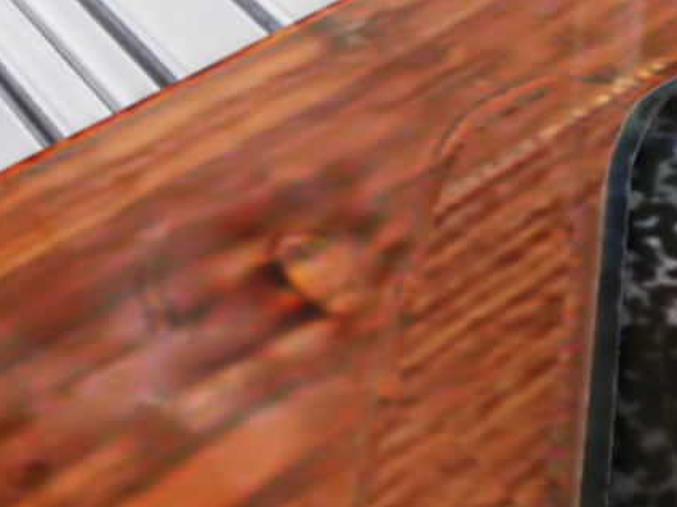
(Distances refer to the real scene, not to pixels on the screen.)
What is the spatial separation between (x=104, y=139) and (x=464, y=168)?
105mm

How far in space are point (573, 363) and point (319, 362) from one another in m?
0.063

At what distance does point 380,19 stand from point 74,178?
0.110 meters

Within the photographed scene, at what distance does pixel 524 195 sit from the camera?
37.8 centimetres

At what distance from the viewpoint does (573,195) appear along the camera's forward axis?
377 millimetres

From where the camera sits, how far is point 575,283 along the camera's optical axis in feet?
1.164

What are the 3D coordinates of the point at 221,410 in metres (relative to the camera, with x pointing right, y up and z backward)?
(-0.028, -0.038, -0.336)

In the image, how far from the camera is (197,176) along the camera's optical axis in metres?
0.393

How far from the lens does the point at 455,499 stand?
0.313 metres

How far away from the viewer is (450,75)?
0.415 metres

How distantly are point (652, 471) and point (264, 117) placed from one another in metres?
0.171

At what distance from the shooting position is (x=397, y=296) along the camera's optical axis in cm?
35.6

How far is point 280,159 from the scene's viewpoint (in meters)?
0.395

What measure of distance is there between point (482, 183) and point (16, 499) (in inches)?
5.90

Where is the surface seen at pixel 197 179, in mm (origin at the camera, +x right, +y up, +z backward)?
(-40, 21, -392)

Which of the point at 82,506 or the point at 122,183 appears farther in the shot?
the point at 122,183

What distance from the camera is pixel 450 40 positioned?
427mm

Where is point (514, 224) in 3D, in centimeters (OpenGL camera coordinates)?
(4.8, 0.8, -37.1)

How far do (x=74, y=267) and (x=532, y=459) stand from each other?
134 millimetres

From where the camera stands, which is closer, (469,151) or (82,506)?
(82,506)
